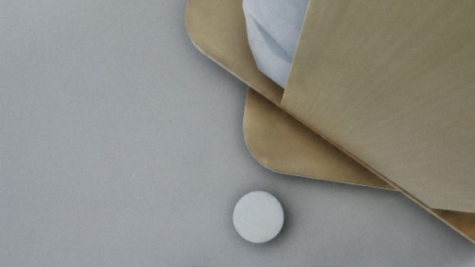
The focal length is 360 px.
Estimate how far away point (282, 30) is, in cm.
12.9
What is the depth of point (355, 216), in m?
0.21
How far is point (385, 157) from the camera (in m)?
0.16
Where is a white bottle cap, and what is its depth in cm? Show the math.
Pixel: (264, 217)
Edges: (258, 190), (258, 242)
Size in pixels = 242 - 190 = 52 px
Physical size ~ 2.9 cm
Distance = focal length * physical size / size in pixels = 360 * 2.9 / 52 = 20.1 cm
